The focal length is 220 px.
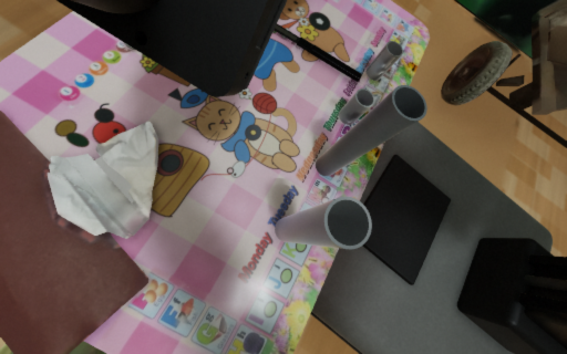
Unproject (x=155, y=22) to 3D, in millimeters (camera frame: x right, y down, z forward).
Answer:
(-38, -45, 64)

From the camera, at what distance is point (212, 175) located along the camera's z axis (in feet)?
0.797

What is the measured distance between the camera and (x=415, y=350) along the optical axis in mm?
357

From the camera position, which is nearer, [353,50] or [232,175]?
[232,175]

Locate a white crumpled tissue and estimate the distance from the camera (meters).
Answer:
[86, 197], 0.201 meters

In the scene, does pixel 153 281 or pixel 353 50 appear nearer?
pixel 153 281

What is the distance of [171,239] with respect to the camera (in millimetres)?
218

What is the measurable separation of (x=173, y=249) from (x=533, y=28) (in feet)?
3.288

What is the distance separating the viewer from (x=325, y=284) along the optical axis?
0.352 m

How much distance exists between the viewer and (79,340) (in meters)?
0.180

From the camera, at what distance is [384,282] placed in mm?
375

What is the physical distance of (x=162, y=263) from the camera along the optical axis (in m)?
0.211

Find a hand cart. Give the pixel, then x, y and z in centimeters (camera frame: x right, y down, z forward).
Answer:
(542,90), at (60.1, -20.2, 50.5)

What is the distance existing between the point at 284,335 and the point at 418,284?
11.63 inches

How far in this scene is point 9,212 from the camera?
0.632 ft

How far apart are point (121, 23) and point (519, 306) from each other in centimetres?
53.5

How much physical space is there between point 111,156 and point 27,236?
0.094 metres

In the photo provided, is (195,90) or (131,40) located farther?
(195,90)

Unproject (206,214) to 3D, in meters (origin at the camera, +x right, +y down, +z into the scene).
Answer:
(-0.082, 0.039, 0.231)
